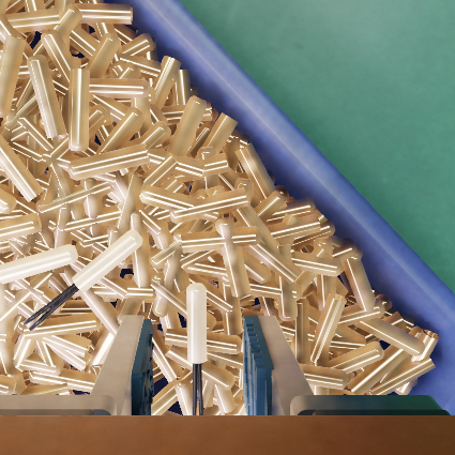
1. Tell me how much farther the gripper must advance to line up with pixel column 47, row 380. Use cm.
1.1 cm
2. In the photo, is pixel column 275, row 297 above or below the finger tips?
above
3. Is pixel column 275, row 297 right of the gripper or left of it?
right
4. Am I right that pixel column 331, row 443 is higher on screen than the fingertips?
no
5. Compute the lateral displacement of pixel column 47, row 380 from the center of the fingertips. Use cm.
left 4.6 cm
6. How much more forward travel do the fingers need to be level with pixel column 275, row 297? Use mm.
11 mm
